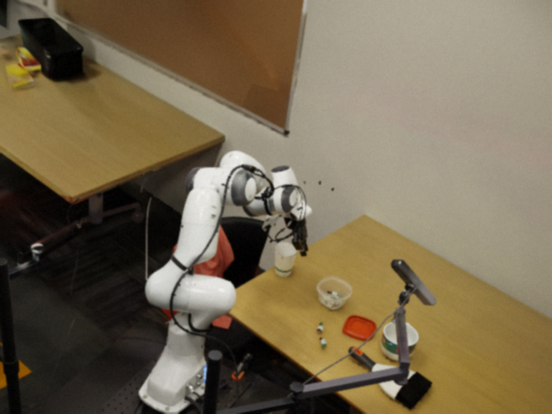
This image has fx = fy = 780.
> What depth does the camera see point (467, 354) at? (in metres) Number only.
2.74
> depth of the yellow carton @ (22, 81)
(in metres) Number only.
3.98
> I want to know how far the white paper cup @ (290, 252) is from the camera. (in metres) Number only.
2.99
